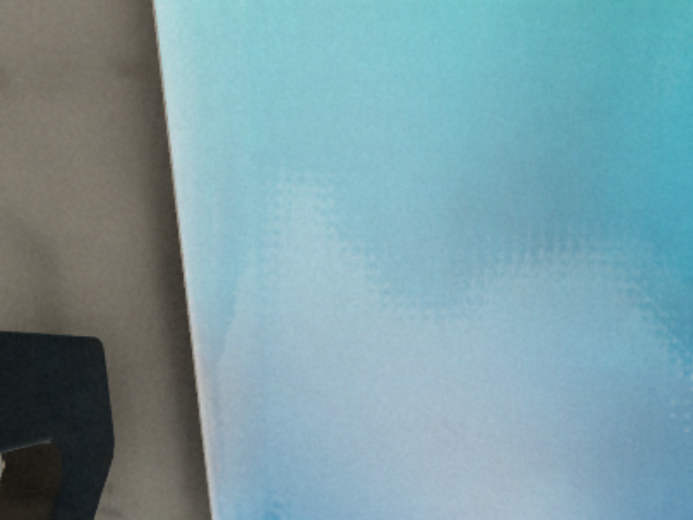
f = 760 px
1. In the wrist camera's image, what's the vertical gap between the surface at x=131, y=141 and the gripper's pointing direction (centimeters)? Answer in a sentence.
Aligning the fingers with the surface at x=131, y=141, as seen in the wrist camera, takes a vertical move of 2.8 centimeters up.
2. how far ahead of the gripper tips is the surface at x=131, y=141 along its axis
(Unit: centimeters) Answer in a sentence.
Along where the gripper points, the separation between its tips and the surface at x=131, y=141 is 0.6 centimeters.
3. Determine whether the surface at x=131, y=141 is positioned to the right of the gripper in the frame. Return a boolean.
false
